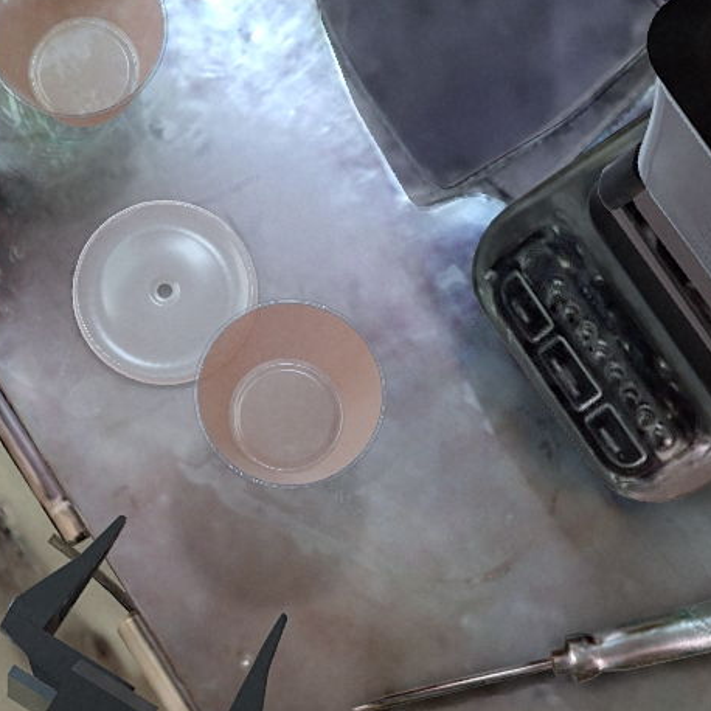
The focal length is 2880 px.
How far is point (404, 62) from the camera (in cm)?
153.6
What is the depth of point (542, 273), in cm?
140.9
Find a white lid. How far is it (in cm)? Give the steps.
Position in the image: (126, 283)
Edge pixels: (100, 358), (218, 217)
Size in pixels = sqrt((218 - 100)**2 + (358 - 217)**2) = 184 px
Physical size ~ 9.8 cm
Distance from the camera = focal length * physical size / size in pixels = 2880 * 9.8 / 184 = 153.4 cm
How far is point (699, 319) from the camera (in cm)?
134.1
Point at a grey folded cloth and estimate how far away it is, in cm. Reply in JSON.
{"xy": [494, 30], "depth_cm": 153.3}
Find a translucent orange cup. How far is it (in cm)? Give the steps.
Position in the image: (275, 376)
Edge pixels: (192, 394), (386, 394)
Size in pixels = 386 - 192 = 194 px
Physical size ~ 9.5 cm
Distance from the camera = focal length * physical size / size in pixels = 2880 * 9.5 / 194 = 141.0 cm
